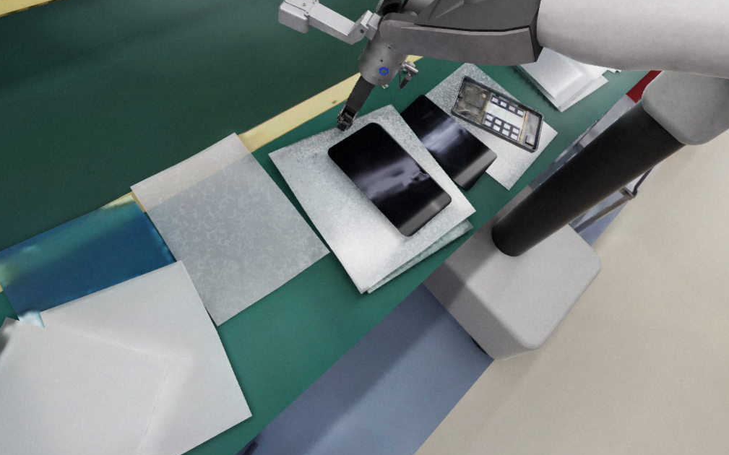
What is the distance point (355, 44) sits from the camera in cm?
94.1

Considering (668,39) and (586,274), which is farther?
(586,274)

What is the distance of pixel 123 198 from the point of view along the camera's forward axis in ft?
2.191

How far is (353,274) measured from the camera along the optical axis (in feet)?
2.255

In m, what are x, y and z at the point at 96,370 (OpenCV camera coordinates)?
(-0.330, 0.176, 0.561)

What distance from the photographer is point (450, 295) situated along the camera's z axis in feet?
4.734

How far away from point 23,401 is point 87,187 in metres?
0.295

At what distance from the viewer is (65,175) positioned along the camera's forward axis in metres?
0.666

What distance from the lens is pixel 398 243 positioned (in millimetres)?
722

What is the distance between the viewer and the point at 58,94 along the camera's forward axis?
0.720m

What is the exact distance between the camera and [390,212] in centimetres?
72.7

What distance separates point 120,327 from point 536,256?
4.021 feet

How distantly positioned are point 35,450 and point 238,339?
247mm

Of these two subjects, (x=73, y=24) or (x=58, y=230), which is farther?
(x=73, y=24)

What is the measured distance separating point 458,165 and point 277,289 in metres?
0.415

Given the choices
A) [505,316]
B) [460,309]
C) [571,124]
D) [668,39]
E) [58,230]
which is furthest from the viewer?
[460,309]

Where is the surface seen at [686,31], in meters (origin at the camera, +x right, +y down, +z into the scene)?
(0.265, -0.161, 0.373)

